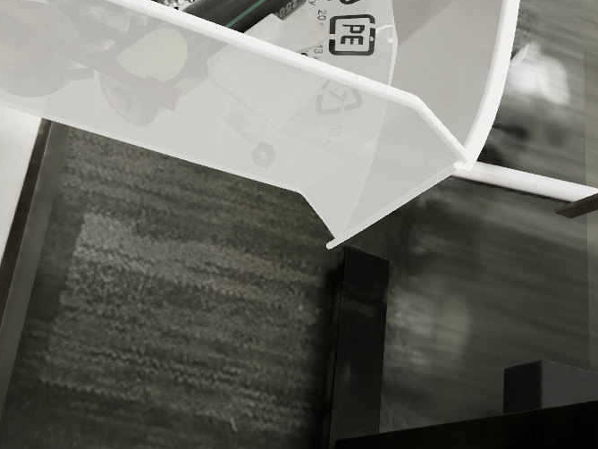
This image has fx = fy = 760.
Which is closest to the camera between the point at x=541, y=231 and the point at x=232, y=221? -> the point at x=232, y=221
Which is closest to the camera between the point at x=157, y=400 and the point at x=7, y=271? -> the point at x=7, y=271
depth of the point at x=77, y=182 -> ~1069 millimetres
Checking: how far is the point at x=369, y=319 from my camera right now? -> ~1102 millimetres
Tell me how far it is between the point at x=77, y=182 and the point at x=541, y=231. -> ~777 millimetres
